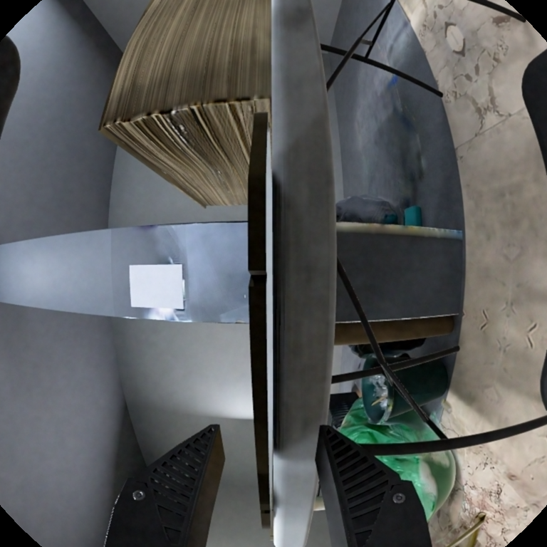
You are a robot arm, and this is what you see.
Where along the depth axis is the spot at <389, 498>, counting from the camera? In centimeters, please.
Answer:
About 5.3 centimeters from the camera.
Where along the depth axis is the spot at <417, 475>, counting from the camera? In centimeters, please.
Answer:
About 52.3 centimeters from the camera.
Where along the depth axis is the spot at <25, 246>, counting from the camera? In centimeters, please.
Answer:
About 77.1 centimeters from the camera.
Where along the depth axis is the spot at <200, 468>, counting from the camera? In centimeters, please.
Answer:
About 7.1 centimeters from the camera.
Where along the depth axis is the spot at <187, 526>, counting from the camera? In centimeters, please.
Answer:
About 4.4 centimeters from the camera.
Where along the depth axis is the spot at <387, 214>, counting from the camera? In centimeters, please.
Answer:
About 121.0 centimeters from the camera.
